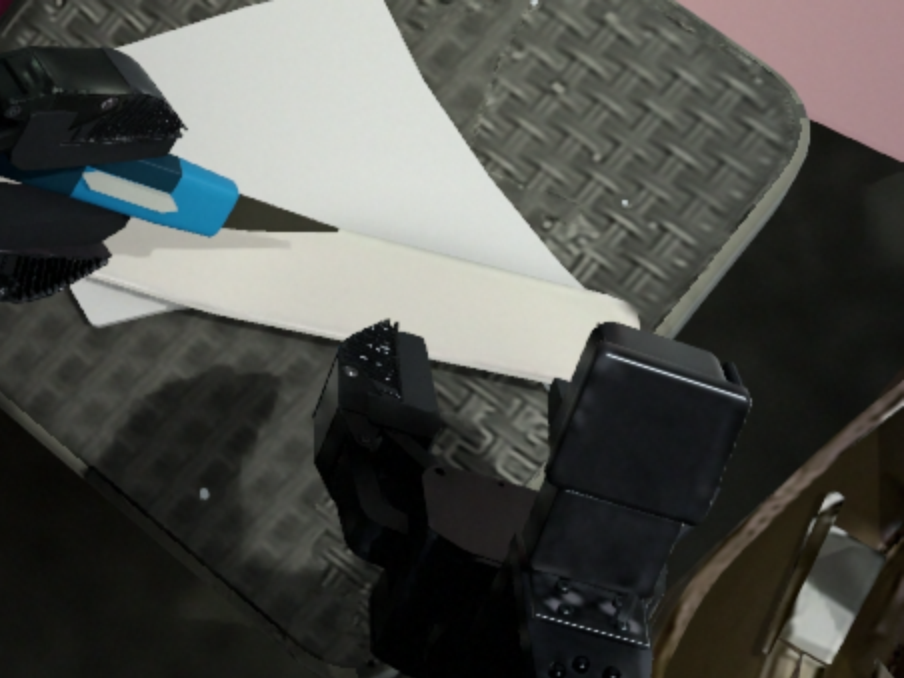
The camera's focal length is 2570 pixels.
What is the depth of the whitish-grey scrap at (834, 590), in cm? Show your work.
Real span ≈ 5.4 cm
Endpoints: (804, 651), (859, 541)
Span in the image = √((859 - 804)² + (651 - 541)²) = 123 px
Distance = focal length × real span / span in the image = 2570 × 5.4 / 123 = 112.8 cm
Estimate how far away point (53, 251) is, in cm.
96.9
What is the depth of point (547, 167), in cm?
107.8
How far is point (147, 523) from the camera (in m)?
1.06
